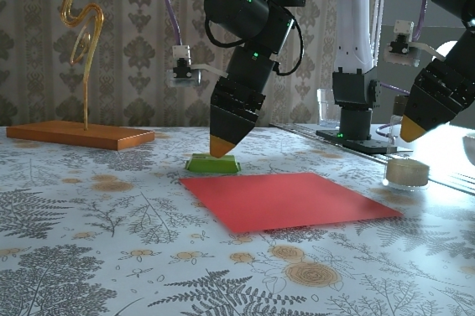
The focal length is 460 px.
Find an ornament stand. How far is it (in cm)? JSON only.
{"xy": [96, 138], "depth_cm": 73.8}
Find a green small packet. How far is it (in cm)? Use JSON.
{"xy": [195, 160], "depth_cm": 62.3}
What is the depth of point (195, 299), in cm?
29.5
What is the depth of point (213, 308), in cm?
28.6
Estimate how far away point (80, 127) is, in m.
0.822
